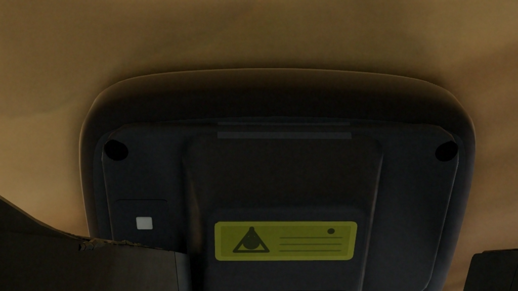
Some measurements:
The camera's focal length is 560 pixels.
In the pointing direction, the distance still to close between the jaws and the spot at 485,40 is 2.4 centimeters.
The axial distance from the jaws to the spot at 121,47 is 2.1 centimeters.
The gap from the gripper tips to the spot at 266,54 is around 3.8 centimeters.
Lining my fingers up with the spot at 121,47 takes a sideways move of 3.9 centimeters left.
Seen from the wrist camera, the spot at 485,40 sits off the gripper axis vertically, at 3.1 centimeters up.
